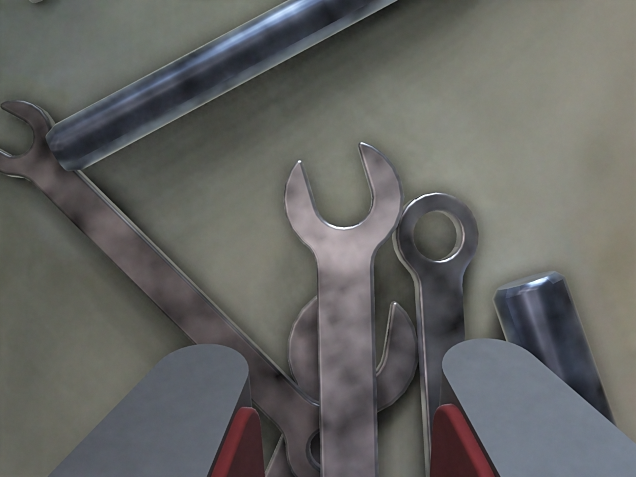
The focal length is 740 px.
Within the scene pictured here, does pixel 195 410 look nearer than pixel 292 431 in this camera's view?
Yes

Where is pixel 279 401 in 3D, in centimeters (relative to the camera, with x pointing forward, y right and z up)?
(17.3, -0.9, -3.8)

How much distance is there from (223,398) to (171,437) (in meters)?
0.013

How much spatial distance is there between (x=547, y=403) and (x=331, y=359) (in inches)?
2.05

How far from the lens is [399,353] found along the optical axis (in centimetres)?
17.8

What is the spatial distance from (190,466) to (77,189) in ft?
0.275

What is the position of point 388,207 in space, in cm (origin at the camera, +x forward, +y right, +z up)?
(16.9, 1.6, 0.7)

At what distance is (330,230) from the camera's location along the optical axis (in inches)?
6.66

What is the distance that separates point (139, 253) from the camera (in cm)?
17.7

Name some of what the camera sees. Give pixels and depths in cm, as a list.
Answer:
- steel rod (132, 101): 16.8 cm
- larger silver open-end wrench (342, 416): 16.8 cm
- small grey open-end wrench (294, 416): 17.3 cm

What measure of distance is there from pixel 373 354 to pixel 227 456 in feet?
0.171

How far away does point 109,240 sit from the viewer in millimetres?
177

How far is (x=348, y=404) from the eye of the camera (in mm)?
168

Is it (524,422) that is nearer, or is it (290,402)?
(524,422)

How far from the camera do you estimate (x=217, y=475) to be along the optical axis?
0.122 metres

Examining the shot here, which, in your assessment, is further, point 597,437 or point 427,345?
point 427,345

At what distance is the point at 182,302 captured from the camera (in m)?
0.176

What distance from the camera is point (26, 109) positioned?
7.08 inches
